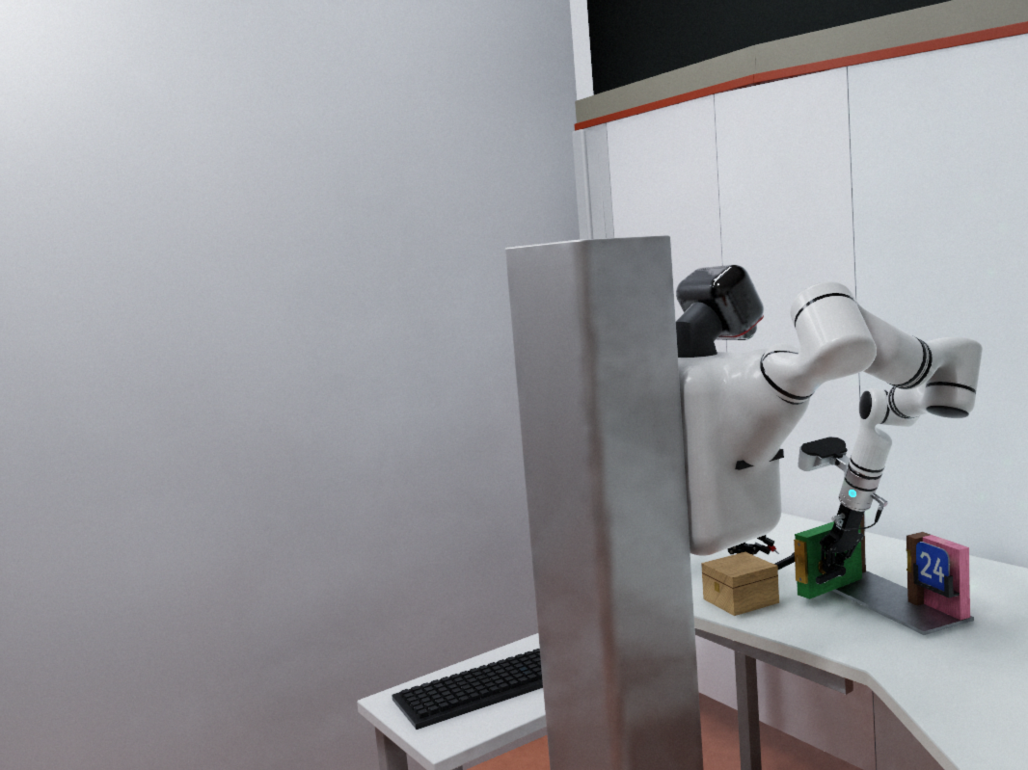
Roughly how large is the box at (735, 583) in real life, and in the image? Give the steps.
Actual size ≈ 13.8 cm
Edge pixels: (703, 586), (778, 581)
Size in the image = √((778 − 703)² + (586 − 581)²) = 75 px
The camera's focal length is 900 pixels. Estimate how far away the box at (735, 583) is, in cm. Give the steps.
Distance from the camera = focal length × actual size / size in the image = 900 × 13.8 / 75 = 165.6 cm
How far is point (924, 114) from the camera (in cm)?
175.5
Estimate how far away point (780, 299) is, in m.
2.113
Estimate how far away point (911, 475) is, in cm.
190.9
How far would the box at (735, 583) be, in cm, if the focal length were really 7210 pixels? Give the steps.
Distance from the camera = focal length × actual size / size in the image = 7210 × 13.8 / 75 = 1326.6 cm
